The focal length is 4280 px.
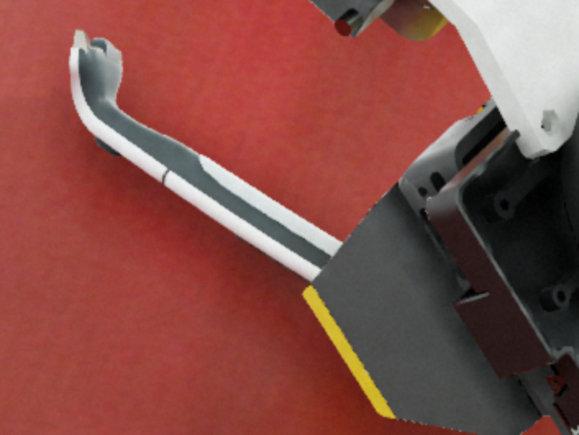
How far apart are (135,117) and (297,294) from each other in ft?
0.21

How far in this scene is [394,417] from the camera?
93.9 cm

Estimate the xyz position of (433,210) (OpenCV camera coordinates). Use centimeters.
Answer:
(2.9, -0.1, 87.1)

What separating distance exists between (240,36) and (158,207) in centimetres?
6.4

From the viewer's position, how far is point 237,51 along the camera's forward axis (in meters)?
1.04

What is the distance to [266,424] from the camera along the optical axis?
961mm

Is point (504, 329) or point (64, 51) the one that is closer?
point (504, 329)

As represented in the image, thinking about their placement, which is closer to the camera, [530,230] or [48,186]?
[530,230]

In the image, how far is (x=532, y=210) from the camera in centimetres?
88.5

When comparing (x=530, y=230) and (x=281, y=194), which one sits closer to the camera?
(x=530, y=230)

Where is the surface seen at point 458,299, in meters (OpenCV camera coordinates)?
(0.035, 0.017, 0.883)

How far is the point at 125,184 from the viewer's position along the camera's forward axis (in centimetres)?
100.7

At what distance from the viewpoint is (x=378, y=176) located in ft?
3.35

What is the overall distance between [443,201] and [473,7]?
1.62 inches

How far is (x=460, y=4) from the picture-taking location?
2.876 feet

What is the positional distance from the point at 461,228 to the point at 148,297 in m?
0.13

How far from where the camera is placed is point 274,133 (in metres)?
1.03
